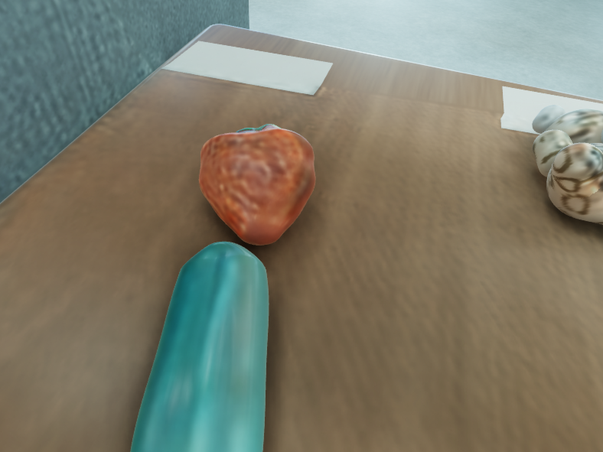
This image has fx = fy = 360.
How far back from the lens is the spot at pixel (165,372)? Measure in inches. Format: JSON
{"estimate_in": 3.1}
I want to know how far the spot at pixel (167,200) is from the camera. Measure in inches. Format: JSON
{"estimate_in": 5.6}
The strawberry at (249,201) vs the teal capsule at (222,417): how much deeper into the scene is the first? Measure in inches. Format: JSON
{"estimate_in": 1.5}
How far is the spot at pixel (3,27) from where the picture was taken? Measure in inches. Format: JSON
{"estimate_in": 5.2}
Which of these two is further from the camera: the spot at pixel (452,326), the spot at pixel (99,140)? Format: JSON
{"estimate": "spot at pixel (99,140)"}
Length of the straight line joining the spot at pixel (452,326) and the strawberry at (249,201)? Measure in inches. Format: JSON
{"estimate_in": 3.1}
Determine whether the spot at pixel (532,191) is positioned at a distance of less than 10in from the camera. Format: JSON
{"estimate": true}
